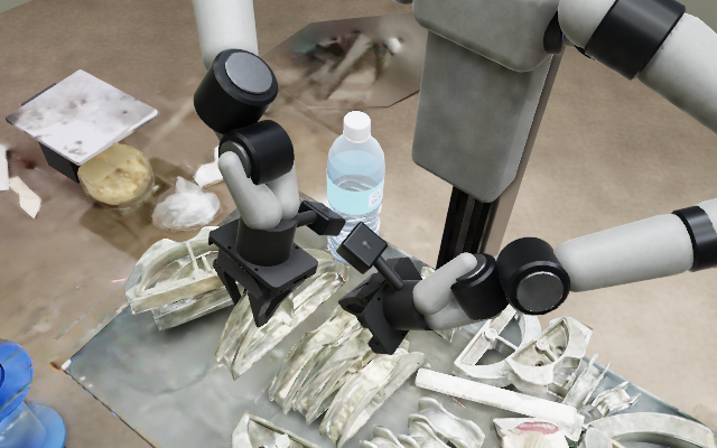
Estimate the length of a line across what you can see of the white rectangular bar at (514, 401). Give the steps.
Real span ~ 20.1 cm
Edge pixels: (416, 376), (575, 417)
Span in the image = sqrt((575 - 416)**2 + (417 - 376)**2) = 164 px
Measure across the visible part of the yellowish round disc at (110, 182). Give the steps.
Real span ~ 23.2 cm
Edge pixels: (89, 196), (148, 160)
Span in the image = sqrt((148 - 89)**2 + (196 - 160)**2) = 69 px
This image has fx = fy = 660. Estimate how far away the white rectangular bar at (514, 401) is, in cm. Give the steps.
Depth = focal length * real span / span in the image = 660 * 20.1 / 164 = 80.9 cm
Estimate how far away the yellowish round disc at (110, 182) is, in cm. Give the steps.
Depth = focal length * real span / span in the image = 660 * 23.2 / 69 = 221.9 cm
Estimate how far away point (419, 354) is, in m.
0.85
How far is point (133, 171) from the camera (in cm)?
223.6
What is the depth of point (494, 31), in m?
0.82
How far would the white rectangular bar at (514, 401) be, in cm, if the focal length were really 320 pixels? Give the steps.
Depth = focal length * real span / span in the image = 320 * 20.1 / 164 = 39.2 cm
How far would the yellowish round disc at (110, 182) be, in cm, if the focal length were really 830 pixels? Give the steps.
Depth = focal length * real span / span in the image = 830 * 23.2 / 69 = 279.1 cm
